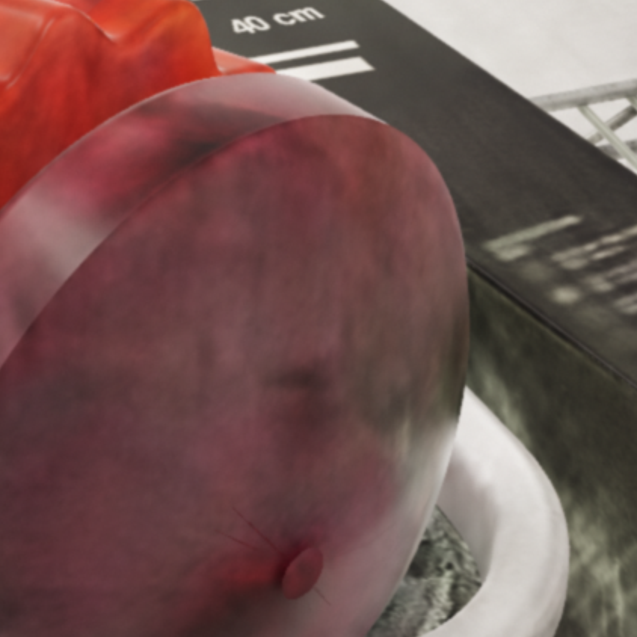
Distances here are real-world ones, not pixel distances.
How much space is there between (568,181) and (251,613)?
23.0cm

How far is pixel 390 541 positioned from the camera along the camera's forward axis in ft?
1.943

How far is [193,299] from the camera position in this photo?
1.709 ft

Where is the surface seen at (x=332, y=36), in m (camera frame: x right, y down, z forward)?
(0.004, -0.074, 0.815)

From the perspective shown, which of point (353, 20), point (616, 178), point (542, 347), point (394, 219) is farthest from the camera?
point (353, 20)

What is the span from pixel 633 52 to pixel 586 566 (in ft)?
2.192

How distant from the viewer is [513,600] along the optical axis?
1.982 ft

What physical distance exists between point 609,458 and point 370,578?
0.127m

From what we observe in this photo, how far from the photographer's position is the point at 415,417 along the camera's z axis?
0.584 meters

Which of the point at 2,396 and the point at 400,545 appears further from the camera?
the point at 400,545

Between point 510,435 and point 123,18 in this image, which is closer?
point 123,18

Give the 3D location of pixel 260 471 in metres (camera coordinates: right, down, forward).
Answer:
(-0.010, 0.027, 0.541)

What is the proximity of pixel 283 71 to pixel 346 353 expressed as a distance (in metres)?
0.255

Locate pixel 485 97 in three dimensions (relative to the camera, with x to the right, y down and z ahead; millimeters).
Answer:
(43, -56, 790)

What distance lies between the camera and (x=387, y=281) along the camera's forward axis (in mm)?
561

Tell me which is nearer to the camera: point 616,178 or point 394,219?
point 394,219

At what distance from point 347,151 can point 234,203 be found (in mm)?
31

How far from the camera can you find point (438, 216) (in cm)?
57.8

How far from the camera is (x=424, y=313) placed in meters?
0.577

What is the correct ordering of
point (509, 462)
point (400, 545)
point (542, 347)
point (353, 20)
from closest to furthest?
point (400, 545)
point (509, 462)
point (542, 347)
point (353, 20)

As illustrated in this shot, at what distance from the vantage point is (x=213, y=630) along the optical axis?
55.2 cm

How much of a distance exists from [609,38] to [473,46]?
6.2cm

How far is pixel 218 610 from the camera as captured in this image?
54.9 cm
